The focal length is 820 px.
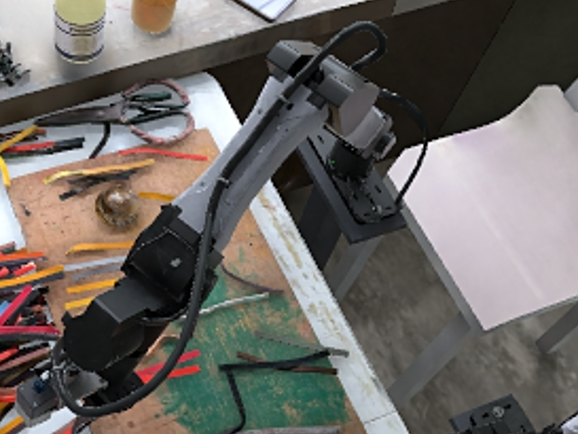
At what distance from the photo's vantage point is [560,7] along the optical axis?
1893 mm

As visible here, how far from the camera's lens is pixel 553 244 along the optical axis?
1466 millimetres

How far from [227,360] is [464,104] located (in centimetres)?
122.8

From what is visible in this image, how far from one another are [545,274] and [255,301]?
1.893 feet

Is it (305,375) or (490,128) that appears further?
(490,128)

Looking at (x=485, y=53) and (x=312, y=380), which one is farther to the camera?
(x=485, y=53)

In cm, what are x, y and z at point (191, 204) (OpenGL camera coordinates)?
(-9.6, 1.2, -79.1)

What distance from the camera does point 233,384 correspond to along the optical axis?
3.336 ft

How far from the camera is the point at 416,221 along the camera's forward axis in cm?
144.8

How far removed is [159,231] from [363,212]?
0.472 m

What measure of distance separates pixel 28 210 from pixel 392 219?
52.3 centimetres

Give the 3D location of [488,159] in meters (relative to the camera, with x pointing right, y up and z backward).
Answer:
(0.357, 0.102, -1.544)

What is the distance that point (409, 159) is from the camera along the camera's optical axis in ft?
4.939

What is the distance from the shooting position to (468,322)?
1.386m

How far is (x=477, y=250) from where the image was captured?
1424 millimetres

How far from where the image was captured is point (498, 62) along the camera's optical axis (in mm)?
1965

